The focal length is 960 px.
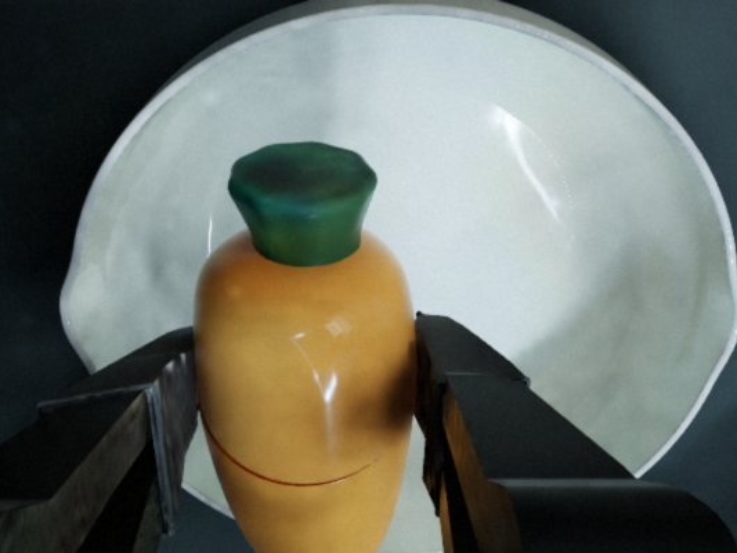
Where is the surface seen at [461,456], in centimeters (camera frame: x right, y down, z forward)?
(1.2, 2.3, 12.1)

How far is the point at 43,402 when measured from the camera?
0.419ft

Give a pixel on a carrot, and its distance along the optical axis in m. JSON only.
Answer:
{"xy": [321, 364], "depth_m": 0.134}

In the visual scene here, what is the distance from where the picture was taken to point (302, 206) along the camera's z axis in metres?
0.129

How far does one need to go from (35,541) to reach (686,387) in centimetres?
12.5

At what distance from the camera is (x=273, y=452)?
0.466ft

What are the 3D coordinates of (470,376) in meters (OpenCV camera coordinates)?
(0.014, 0.014, 0.131)

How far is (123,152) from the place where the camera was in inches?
6.20

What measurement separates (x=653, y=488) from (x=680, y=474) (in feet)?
0.489

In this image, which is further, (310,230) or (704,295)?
(704,295)

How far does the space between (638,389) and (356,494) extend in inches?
2.97

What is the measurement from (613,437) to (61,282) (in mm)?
121

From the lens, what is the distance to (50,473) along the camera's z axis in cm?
11.1

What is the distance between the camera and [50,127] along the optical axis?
19.1cm

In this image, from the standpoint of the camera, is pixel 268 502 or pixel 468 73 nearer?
pixel 268 502

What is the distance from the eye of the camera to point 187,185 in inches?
7.41

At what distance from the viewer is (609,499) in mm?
90
